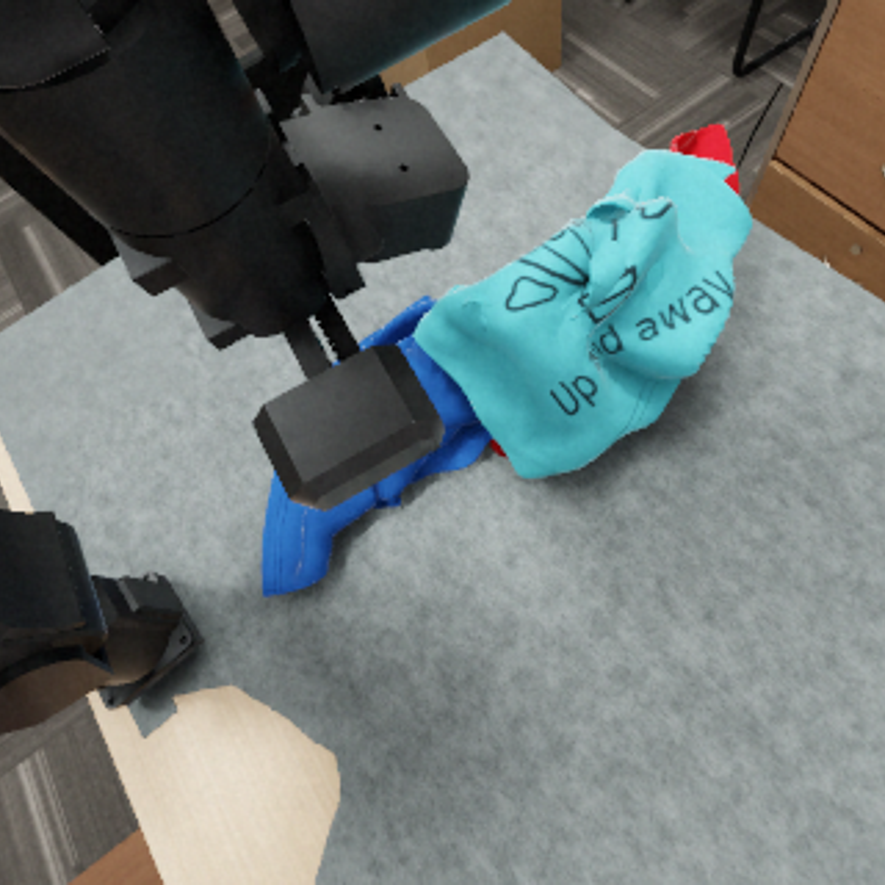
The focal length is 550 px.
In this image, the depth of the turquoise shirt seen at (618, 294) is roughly 33 cm.
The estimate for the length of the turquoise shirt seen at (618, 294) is 24 cm.
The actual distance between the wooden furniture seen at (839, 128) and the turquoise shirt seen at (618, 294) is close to 101 cm.
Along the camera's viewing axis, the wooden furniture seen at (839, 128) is 101 cm out.
